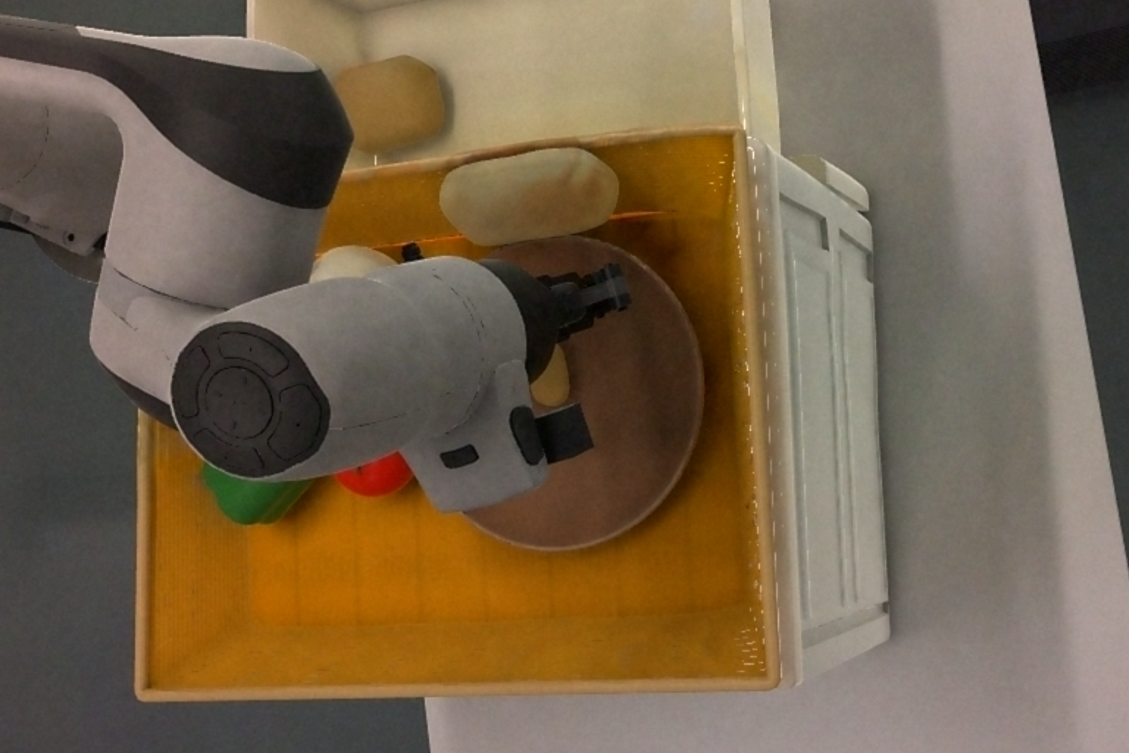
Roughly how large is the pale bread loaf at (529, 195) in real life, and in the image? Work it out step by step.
True span: about 11.3 cm
Edges: (441, 209), (618, 182)
Apparent span = sqrt((618 - 441)^2 + (209 - 182)^2) = 179 px
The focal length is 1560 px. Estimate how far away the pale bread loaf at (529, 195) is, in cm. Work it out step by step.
Depth = focal length * true span / apparent span = 1560 * 11.3 / 179 = 98.5 cm
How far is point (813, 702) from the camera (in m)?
1.26
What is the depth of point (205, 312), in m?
0.70
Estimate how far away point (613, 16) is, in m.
1.18
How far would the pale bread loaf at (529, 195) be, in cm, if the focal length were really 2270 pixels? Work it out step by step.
Depth = focal length * true span / apparent span = 2270 * 11.3 / 179 = 143.3 cm
